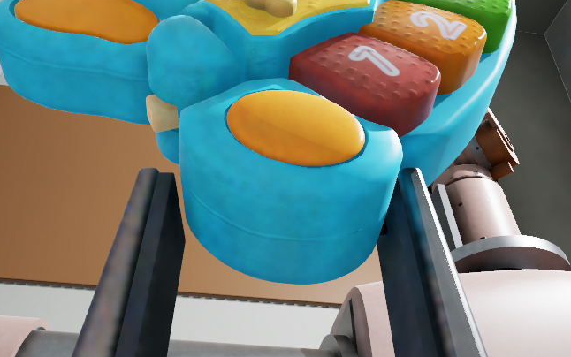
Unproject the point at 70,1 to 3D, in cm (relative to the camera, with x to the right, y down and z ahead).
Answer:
(-5.5, -4.5, 14.0)

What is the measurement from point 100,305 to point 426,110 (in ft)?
0.232

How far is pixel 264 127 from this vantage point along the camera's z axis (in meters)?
0.096

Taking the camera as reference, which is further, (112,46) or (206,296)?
(206,296)

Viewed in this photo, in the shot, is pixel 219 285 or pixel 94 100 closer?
pixel 94 100

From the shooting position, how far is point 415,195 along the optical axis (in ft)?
0.349

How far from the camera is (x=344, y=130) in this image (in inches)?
3.82

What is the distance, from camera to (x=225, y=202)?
0.315 ft

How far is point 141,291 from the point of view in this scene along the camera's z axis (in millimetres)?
92

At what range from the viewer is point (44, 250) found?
1919 mm

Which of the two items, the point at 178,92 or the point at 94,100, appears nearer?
the point at 178,92

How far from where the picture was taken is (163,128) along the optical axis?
0.118 meters

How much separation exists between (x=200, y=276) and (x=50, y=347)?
149.7cm

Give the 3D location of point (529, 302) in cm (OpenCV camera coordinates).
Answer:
(22.5, 11.4, 53.2)

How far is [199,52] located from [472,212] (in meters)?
0.639

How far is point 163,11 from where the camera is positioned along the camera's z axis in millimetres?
139

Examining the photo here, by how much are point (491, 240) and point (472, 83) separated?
532 millimetres
